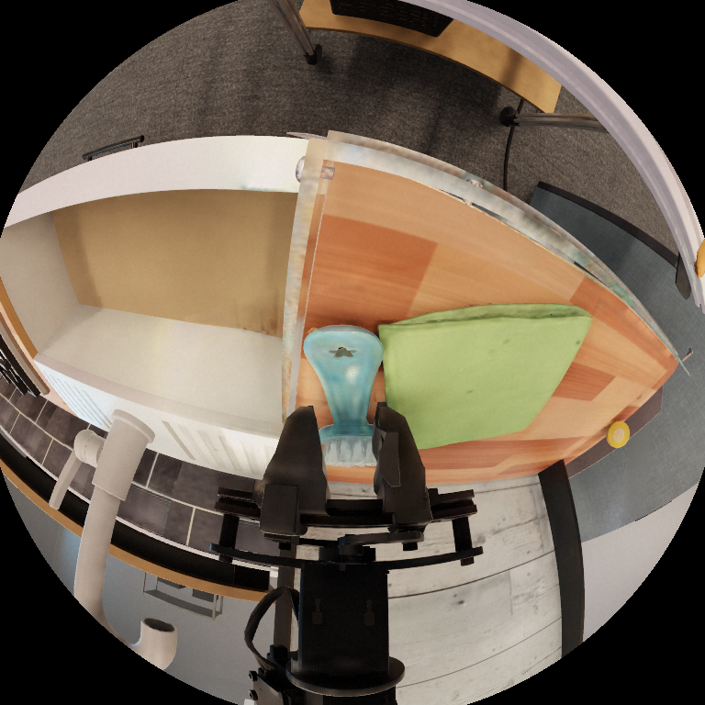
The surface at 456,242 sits 3 inches from the camera.
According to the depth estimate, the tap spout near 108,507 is 4 inches from the camera.
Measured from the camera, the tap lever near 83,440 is 5 inches away.
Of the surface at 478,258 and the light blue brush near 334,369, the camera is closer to the surface at 478,258.
